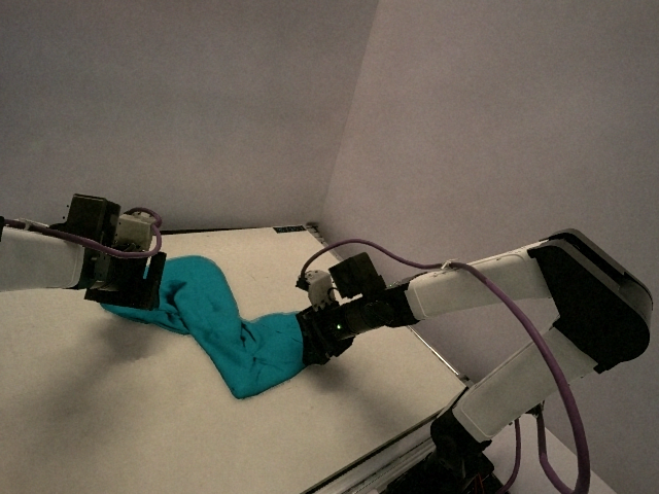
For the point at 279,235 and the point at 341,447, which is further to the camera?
the point at 279,235

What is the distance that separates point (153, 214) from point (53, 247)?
0.767 feet

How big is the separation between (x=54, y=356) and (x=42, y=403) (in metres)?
0.088

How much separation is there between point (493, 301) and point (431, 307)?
3.17 inches

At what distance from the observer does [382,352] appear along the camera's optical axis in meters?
0.787

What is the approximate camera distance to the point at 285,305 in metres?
0.837

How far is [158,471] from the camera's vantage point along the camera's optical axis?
48.2 centimetres

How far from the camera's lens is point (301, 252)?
3.455ft

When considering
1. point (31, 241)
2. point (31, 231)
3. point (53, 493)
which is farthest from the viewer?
point (53, 493)

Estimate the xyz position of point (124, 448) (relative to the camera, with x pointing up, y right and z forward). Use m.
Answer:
(-0.279, -0.285, 0.496)

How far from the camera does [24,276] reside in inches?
12.08

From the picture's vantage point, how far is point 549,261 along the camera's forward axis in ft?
1.163

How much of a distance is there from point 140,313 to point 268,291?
27.6 cm

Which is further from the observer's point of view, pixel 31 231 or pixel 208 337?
pixel 208 337

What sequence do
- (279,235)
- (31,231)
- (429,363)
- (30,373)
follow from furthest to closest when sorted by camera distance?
(279,235), (429,363), (30,373), (31,231)

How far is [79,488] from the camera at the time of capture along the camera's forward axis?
446mm

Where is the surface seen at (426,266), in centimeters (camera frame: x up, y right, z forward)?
(-2.9, 15.0, 55.2)

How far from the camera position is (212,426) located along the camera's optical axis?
0.553 m

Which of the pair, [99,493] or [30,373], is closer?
[99,493]

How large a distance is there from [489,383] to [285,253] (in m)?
0.679

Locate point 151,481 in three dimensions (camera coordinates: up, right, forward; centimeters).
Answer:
(-30.8, -23.4, 47.2)

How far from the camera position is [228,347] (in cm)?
68.1

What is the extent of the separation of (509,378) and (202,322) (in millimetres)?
550
